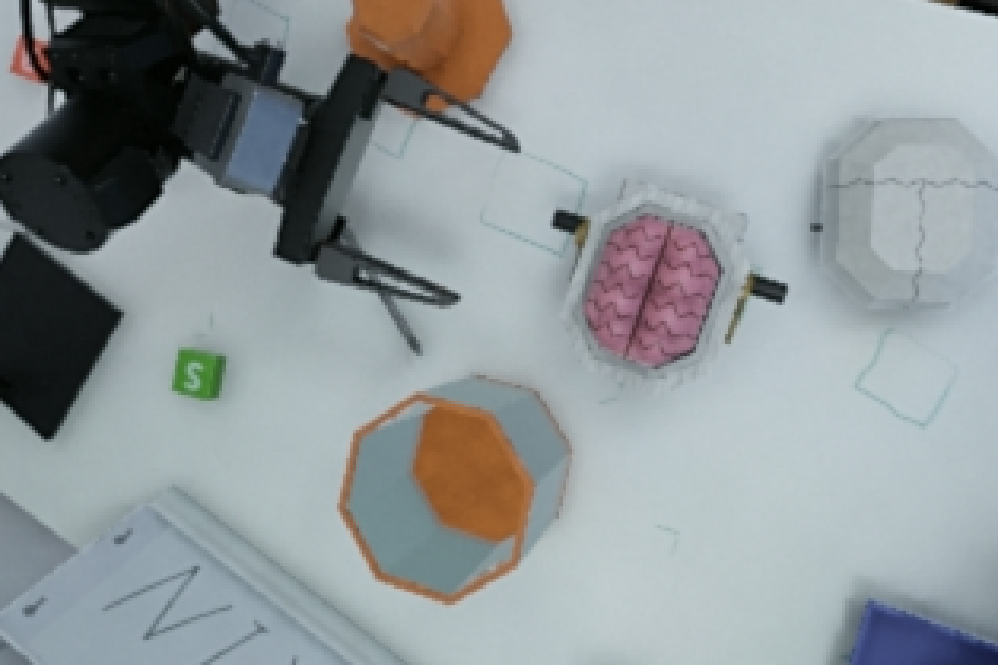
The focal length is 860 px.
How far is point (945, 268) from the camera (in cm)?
41.8
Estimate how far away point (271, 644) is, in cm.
53.3
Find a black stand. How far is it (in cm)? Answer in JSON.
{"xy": [30, 332], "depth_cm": 62.5}
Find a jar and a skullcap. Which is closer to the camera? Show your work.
Jar: at (421, 523), depth ≈ 50.9 cm
Skullcap: at (901, 195), depth ≈ 42.5 cm
Comparison: 42.5 < 50.9
Closer: skullcap
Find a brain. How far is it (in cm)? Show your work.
Location: (669, 281)
Edges: (628, 359), (673, 223)
Size in the image = √((673 - 628)² + (359 - 223)²) = 143 px
Actual size ≈ 7.0 cm
Distance = focal length × actual size / size in the image = 860 × 7.0 / 143 = 42.1 cm
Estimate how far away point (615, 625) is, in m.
0.506
